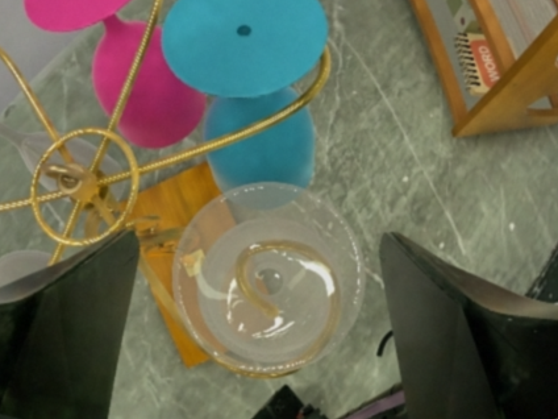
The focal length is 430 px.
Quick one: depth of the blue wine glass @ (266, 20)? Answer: 181 mm, roughly.
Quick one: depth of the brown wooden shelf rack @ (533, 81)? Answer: 370 mm, roughly.
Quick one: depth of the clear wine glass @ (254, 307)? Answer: 148 mm, roughly.
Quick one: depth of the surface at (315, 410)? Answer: 370 mm, roughly.
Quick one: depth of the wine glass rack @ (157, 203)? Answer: 486 mm, roughly.
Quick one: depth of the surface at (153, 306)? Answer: 479 mm, roughly.
